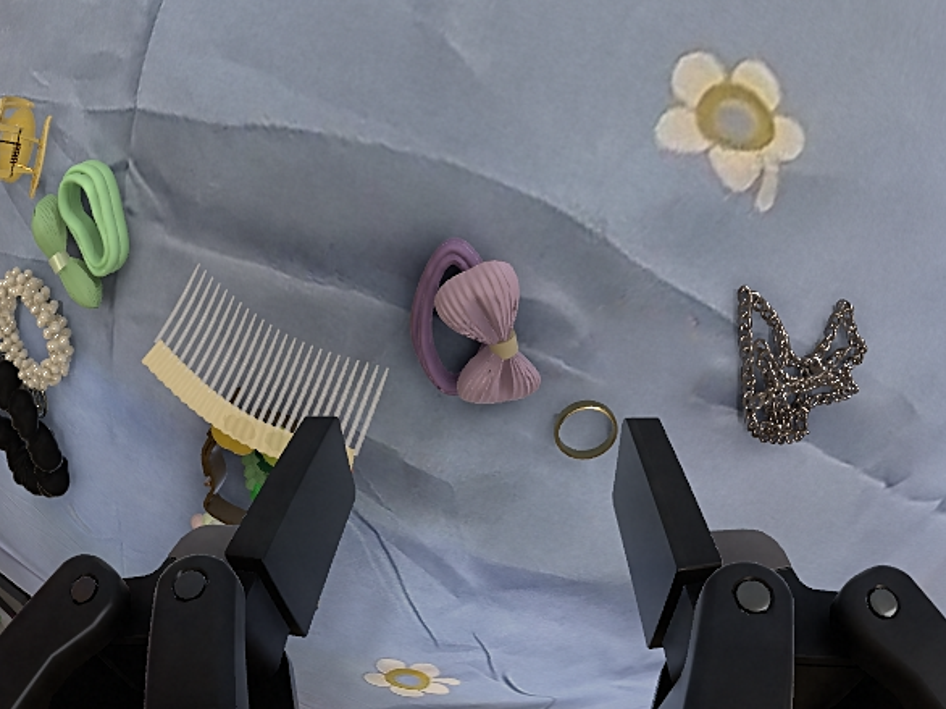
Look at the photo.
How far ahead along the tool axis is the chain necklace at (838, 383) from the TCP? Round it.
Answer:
6 cm
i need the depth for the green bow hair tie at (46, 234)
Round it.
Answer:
11 cm
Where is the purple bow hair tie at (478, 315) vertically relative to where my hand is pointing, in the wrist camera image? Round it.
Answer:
up 1 cm
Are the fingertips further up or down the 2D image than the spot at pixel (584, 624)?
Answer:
up
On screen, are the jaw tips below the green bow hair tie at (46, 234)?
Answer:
yes
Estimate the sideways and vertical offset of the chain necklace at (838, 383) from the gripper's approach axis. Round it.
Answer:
right 14 cm; down 2 cm
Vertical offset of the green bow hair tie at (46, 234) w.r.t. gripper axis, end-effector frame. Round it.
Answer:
up 5 cm
